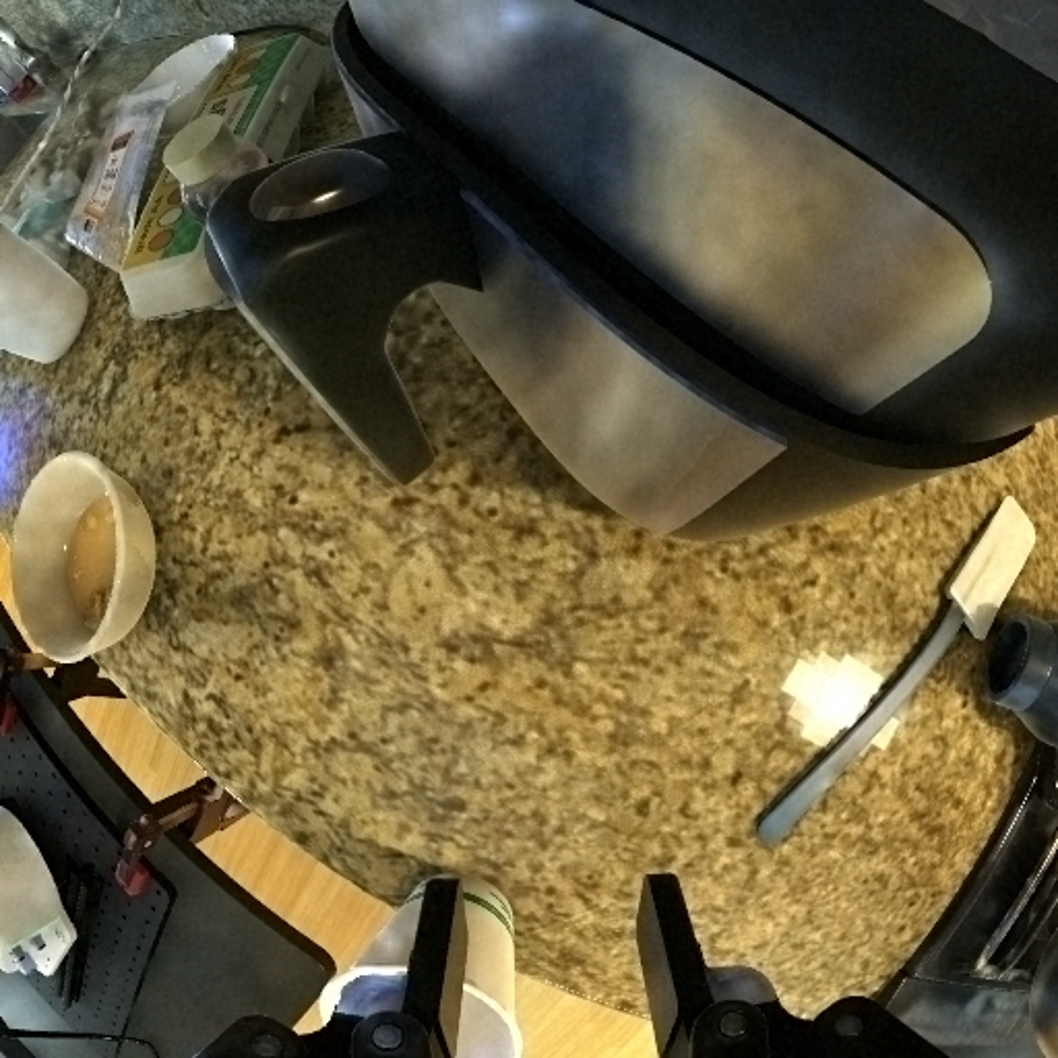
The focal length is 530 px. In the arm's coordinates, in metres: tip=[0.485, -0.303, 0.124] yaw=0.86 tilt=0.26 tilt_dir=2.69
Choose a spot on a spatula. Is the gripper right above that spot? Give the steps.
Spatula: at (994, 567)
Spot straight below the gripper: (560, 726)
Gap right in the image ≈ 0.284 m
Gap up in the image ≈ 0.076 m
Image right, in the arm's axes = (cos(yaw), sin(yaw)) = (cos(0.86), sin(0.86)) = (0.652, 0.758)
Image up, in the arm's axes = (-sin(yaw), cos(yaw)) = (-0.758, 0.652)
Move = gap right × image right + gap up × image up = 0.284 × (0.652, 0.758) + 0.076 × (-0.758, 0.652) = (0.128, 0.265) m
Goal = tip + move = (0.485, -0.303) + (0.128, 0.265) = (0.613, -0.038) m
Distance to move = √(0.128² + 0.265²) = 0.294 m
Lined up (within 0.02 m)? 0.294 ≥ 0.02, so no
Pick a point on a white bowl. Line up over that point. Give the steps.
White bowl: at (56, 544)
Spot straight below the gripper: (560, 726)
Gap right in the image ≈ -0.351 m
Gap up in the image ≈ 0.094 m
Image right, in the arm's axes = (cos(yaw), sin(yaw)) = (cos(0.86), sin(0.86)) = (0.652, 0.758)
Image up, in the arm's axes = (-sin(yaw), cos(yaw)) = (-0.758, 0.652)
Move = gap right × image right + gap up × image up = -0.351 × (0.652, 0.758) + 0.094 × (-0.758, 0.652) = (-0.300, -0.205) m
Goal = tip + move = (0.485, -0.303) + (-0.300, -0.205) = (0.185, -0.508) m
Distance to move = √((-0.300)² + (-0.205)²) = 0.363 m
Already lined up (within 0.02 m)? 0.363 ≥ 0.02, so no
